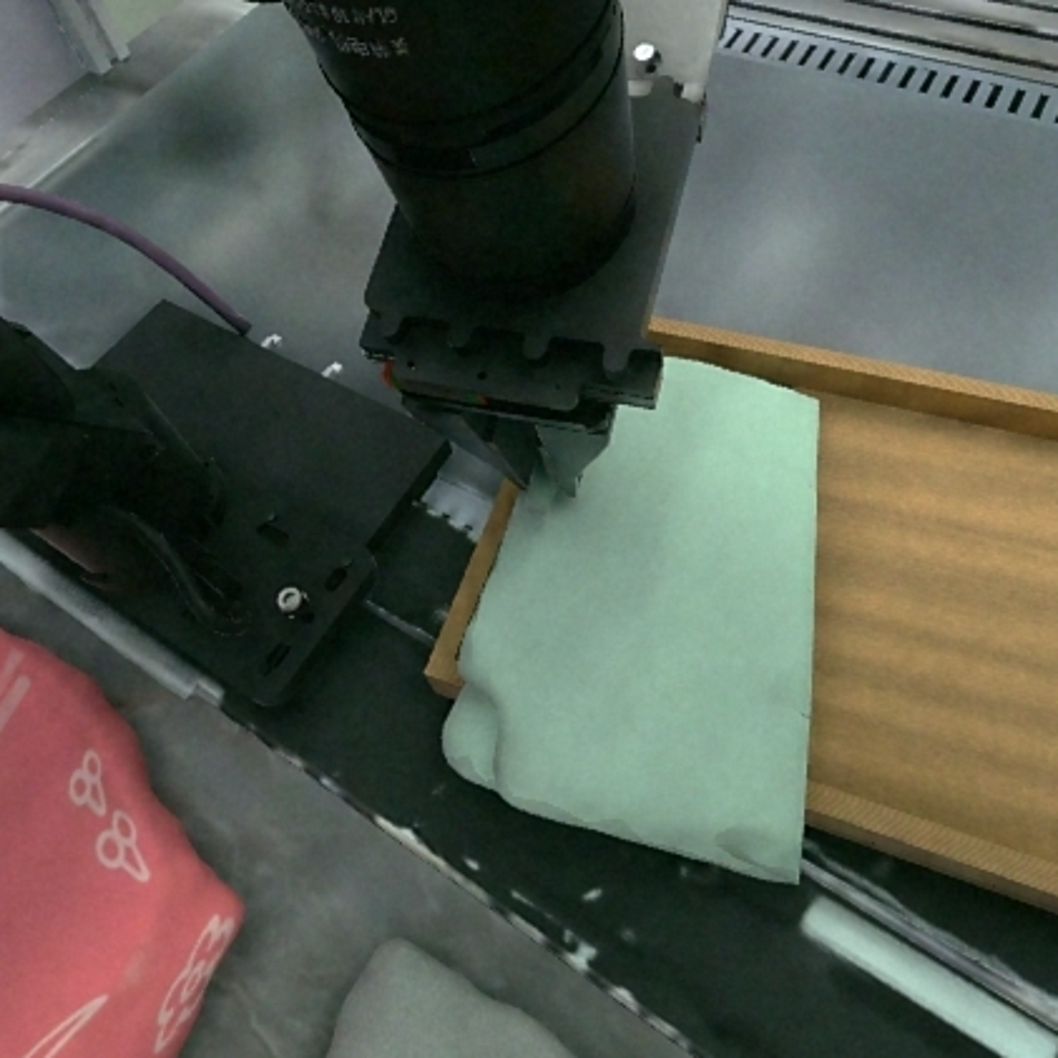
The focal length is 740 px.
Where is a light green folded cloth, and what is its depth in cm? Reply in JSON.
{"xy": [621, 619], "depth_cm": 24.3}
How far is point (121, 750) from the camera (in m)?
0.256
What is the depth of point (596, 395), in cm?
18.5
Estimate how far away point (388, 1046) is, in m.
0.206
